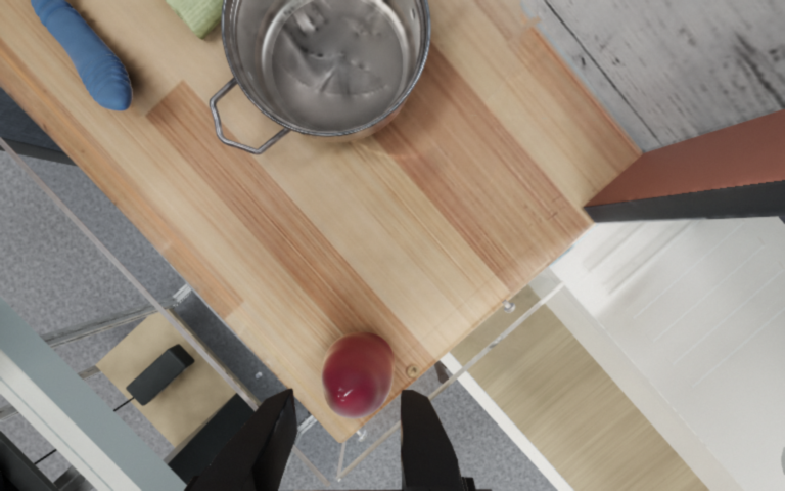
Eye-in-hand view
How close are the fingertips to the silver pot at (371, 63), distance-wise (inches)? Return JSON.
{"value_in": 7}
Distance of pixel (304, 5) from the gripper fingertips (inches)? Return JSON.
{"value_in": 8}
Find: distance between gripper tips and the blue-handled utensil at (101, 84). In inches, please. Return JSON.
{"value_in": 8}
Left or right: where is pixel (209, 63) relative to the jaws? Return JSON.
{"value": "left"}
Fingertips to pixel (126, 3), what's the distance (inches)? Return JSON.
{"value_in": 10}
What's the approach distance from the fingertips to pixel (209, 63) (inches)? Return JSON.
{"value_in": 3}
how much up/down does the arm need to go, in the gripper frame, to face pixel (209, 63) straight on
In inches, please. Return JSON. Use signs: + is up.
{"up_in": 6}
